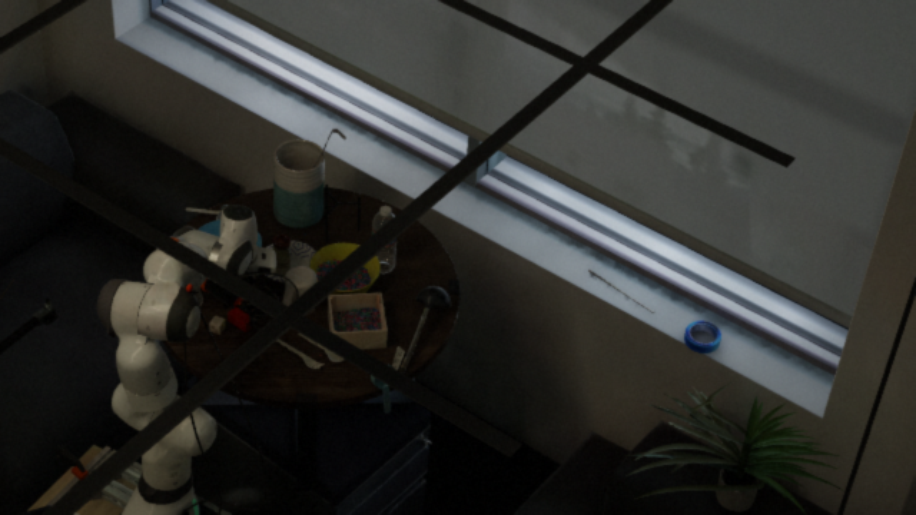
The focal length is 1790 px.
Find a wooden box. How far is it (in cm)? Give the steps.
Pixel: (365, 341)
Edges: (329, 323), (386, 320)
Span in the image = sqrt((386 - 329)**2 + (323 - 320)**2) = 57 px
Physical span ~ 14.2 cm
Depth = focal length * physical span / span in the image = 1790 * 14.2 / 57 = 445.9 cm
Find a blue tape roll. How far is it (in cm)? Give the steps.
Pixel: (692, 344)
Edges: (684, 336), (720, 336)
Span in the image = 720 - 684 = 36 px
Physical span ~ 9.8 cm
Depth = focal length * physical span / span in the image = 1790 * 9.8 / 36 = 487.3 cm
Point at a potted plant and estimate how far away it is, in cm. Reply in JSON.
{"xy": [733, 474], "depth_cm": 460.4}
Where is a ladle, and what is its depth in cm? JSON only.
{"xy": [430, 298], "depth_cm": 439.1}
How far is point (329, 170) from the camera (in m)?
5.213
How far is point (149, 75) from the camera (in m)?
5.500
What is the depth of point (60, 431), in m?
4.981
